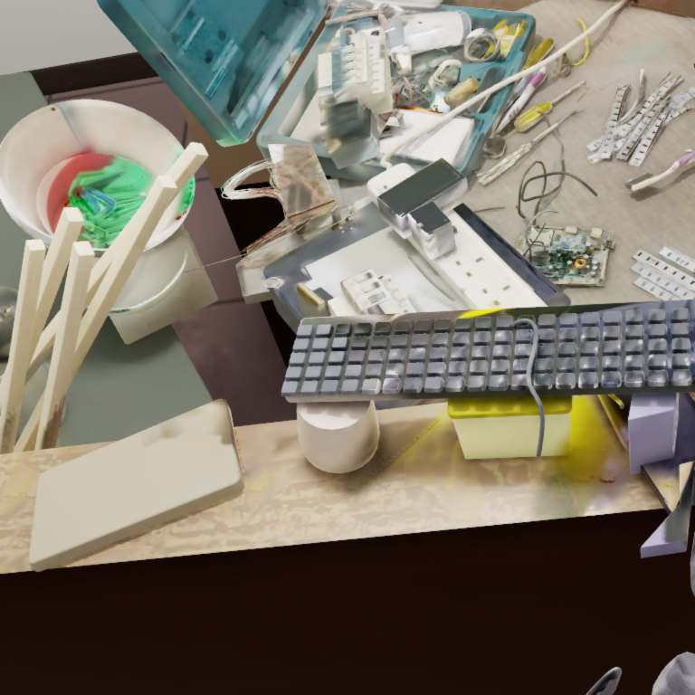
how far away is the white purple toothbrush at (649, 180) from the camera in this shot
Give it in metres. Digits only. 1.47
How far away does the off-white jar at (321, 424) sit from the point where this was shot, in metres? Digits only. 1.11
Looking at this photo, is pixel (214, 11) farther from the camera than the dark grey keyboard at (405, 340)? Write 1 for yes and 0 for no. 1
Guess how far the long perforated strip at (647, 121) is from the lens. Give it in metres. Digits only. 1.56
Is distance camera to the white breaker block at (355, 70) smaller than 0.7 m? Write 1 for yes and 0 for no. 0
